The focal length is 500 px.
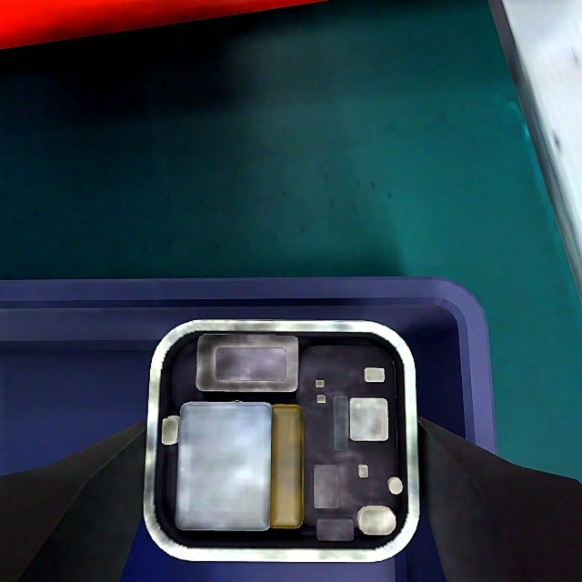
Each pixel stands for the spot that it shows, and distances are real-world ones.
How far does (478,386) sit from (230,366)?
5.8cm

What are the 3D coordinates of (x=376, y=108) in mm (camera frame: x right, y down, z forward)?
(31, -66, 182)

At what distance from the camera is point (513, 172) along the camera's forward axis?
17.8cm

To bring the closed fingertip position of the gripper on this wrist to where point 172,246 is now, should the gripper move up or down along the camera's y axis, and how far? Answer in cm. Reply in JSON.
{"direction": "up", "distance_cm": 4.1}

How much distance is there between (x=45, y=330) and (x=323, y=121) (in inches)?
4.53

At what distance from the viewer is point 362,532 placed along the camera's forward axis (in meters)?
0.084

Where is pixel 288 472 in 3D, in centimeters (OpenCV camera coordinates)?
(0.0, 2.9, 8.2)

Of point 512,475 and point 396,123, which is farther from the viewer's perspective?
point 396,123

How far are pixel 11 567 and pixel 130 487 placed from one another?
0.029 m

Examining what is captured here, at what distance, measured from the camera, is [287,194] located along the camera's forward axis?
0.176 meters

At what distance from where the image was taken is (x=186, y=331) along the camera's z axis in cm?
8.4

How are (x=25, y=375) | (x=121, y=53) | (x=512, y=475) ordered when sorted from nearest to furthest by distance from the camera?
(x=512, y=475)
(x=25, y=375)
(x=121, y=53)

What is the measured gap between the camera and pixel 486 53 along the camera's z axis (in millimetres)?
186

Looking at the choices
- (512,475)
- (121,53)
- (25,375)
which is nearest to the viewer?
(512,475)

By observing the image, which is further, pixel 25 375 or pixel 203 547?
pixel 25 375

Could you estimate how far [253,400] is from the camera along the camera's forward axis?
0.088m

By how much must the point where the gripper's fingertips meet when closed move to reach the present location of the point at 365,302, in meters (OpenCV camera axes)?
(0.018, -0.023, 0.020)

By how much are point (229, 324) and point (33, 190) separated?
0.420 ft

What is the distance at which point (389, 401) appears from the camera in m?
0.086

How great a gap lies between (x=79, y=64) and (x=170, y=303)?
12.2 centimetres

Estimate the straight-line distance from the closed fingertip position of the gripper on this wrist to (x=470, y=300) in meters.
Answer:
0.052

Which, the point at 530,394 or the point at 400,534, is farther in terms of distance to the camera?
the point at 530,394

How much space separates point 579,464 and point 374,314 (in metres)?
0.095

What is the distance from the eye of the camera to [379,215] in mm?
175

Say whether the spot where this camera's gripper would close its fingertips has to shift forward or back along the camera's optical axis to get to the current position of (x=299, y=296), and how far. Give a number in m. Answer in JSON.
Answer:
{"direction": "forward", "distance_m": 0.019}

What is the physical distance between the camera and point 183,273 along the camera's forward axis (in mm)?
171

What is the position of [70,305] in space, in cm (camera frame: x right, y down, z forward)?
(-4.9, 0.3, 11.3)
